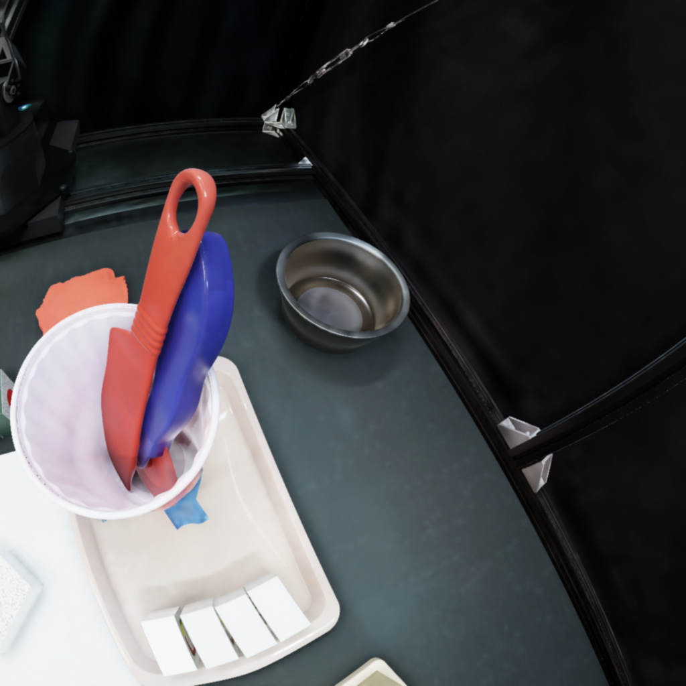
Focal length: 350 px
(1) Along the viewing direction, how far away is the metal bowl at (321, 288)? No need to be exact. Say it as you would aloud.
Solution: Thirty-five centimetres
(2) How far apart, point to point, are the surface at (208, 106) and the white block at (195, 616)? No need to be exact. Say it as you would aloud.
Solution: Sixty-two centimetres
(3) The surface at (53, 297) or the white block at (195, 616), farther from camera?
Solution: The surface at (53, 297)
